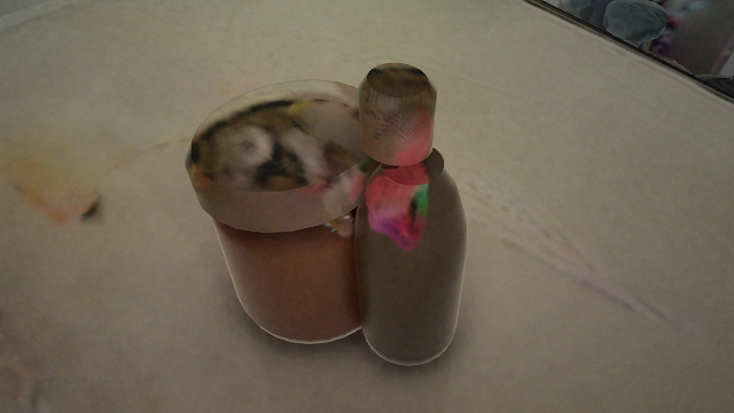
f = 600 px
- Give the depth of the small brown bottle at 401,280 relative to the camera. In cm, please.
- about 19.7 centimetres
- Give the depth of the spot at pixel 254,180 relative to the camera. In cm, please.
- about 18.4 centimetres
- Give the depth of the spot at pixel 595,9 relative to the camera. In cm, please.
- about 72.4 centimetres
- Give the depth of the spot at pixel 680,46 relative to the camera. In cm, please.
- about 72.6 centimetres
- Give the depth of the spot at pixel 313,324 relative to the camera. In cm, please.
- about 23.5 centimetres
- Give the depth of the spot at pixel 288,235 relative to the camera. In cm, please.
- about 20.0 centimetres
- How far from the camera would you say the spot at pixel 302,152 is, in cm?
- about 19.4 centimetres
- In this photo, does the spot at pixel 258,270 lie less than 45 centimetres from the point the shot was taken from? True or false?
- true
